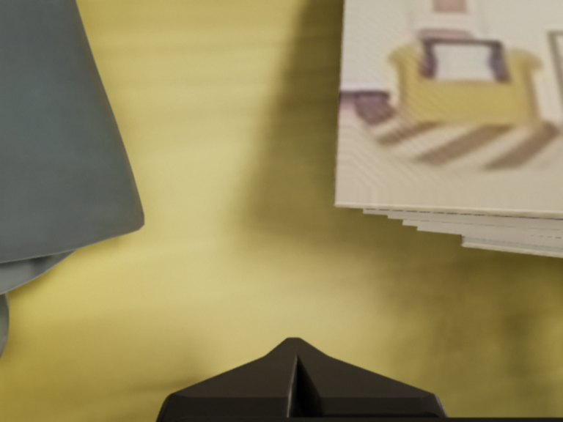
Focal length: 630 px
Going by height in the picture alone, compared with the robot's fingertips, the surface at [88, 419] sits lower.
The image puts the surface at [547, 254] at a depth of 6.9 in.
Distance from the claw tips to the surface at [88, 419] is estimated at 3.7 in.
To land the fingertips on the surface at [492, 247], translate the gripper 2.2 in to the right, 1.1 in up and 0.4 in forward.
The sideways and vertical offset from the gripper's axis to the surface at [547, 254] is 2.8 in to the right and 1.0 in up.
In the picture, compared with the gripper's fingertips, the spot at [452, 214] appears higher.
